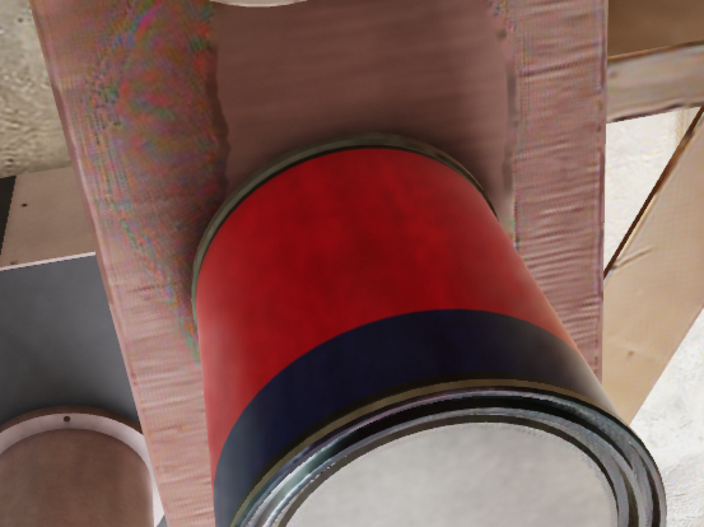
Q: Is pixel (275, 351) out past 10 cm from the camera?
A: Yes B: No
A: A
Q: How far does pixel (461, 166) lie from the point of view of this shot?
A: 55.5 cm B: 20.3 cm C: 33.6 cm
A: C
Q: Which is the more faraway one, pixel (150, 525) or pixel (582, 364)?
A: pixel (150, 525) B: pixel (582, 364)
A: A
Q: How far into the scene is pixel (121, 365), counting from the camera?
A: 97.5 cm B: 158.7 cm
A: A
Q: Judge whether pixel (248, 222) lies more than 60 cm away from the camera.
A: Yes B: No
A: B
